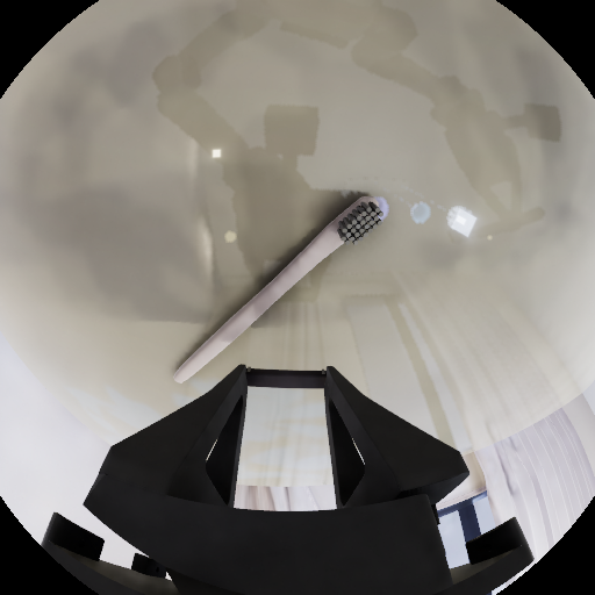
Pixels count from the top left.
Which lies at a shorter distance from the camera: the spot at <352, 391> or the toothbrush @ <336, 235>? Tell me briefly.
That would be the spot at <352, 391>.
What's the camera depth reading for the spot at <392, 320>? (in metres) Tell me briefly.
The spot at <392, 320> sits about 0.140 m away.
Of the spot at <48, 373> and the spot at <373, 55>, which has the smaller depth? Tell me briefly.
The spot at <373, 55> is in front.
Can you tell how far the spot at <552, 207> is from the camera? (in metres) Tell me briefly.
The camera is 0.090 m from the spot at <552, 207>.
